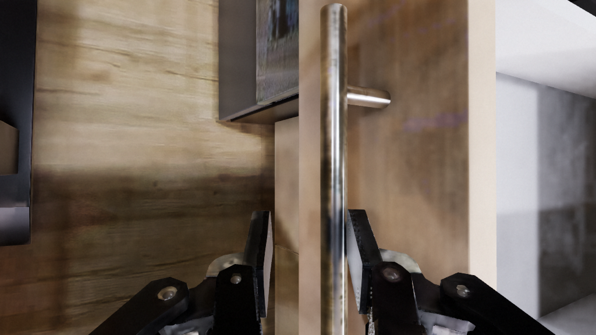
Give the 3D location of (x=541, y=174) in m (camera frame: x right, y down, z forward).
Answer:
(0.259, 0.007, 0.356)

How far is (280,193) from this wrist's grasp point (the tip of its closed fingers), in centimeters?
70.0

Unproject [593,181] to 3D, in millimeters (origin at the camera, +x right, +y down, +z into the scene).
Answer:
(375, 17, 426)

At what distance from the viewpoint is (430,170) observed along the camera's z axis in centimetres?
14.1

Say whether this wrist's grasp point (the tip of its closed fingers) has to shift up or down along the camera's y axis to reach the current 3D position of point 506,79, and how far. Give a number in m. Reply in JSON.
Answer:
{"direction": "up", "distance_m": 0.112}

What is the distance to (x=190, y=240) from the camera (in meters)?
0.88

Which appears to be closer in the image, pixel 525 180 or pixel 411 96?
pixel 411 96

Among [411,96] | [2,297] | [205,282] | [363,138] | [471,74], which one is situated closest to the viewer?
[205,282]

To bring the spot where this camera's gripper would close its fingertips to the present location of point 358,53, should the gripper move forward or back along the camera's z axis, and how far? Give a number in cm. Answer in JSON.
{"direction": "forward", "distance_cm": 3.4}

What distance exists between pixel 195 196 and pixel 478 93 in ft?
2.74

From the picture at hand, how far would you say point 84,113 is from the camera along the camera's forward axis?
0.76 meters

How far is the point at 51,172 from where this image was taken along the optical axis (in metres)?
0.73

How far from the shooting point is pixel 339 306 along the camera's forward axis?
0.467 ft

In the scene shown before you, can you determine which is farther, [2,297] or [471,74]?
[2,297]

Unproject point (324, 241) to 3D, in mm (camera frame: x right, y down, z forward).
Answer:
(11, 32, 144)

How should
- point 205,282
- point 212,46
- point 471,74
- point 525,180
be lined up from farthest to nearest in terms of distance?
point 212,46
point 525,180
point 471,74
point 205,282

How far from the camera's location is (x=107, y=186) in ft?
2.57

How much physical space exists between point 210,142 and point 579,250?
30.81 inches

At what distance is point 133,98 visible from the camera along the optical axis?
2.662 ft

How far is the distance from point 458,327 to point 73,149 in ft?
2.81

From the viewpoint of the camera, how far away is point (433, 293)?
99mm

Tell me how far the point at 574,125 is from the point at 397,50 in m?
0.37

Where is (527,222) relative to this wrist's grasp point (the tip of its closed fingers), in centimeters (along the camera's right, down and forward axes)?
(22.8, 2.8, 19.4)

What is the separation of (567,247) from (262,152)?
0.74 m

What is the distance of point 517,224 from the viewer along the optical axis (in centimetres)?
33.1

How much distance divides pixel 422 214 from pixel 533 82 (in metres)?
0.30

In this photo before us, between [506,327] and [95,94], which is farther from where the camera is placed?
[95,94]
